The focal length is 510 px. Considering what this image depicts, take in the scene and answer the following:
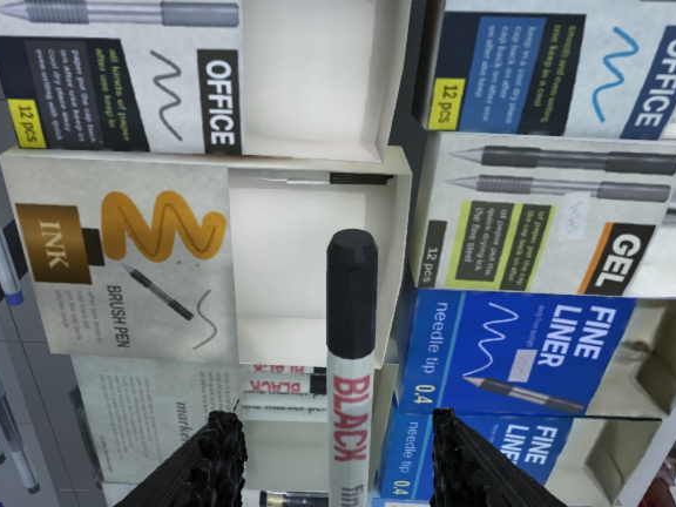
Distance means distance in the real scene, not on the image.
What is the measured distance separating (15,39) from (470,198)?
0.18 metres

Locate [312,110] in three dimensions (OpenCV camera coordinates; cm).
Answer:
(-1.1, -5.9, 21.0)

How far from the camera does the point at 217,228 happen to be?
0.653 ft

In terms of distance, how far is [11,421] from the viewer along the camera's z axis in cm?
29.1

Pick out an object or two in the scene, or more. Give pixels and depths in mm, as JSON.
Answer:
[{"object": "white marker", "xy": [343, 479], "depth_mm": 122}, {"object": "blue pen display box", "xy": [560, 366], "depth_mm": 252}]

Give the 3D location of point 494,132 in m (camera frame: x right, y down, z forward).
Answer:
(0.059, -0.046, 0.195)

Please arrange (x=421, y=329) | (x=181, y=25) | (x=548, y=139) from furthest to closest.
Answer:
(x=421, y=329)
(x=548, y=139)
(x=181, y=25)

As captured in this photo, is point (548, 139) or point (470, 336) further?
point (470, 336)

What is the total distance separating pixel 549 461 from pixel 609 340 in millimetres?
87

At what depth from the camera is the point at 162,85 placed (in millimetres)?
177

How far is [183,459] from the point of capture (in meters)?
0.07

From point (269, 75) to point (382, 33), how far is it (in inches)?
1.84

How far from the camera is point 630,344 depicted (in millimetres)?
283

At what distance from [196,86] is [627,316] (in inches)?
8.27

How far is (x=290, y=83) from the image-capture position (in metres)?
0.20

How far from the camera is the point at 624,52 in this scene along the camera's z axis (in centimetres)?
18.0

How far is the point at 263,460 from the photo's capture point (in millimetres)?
305

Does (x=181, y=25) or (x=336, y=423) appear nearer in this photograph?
(x=336, y=423)
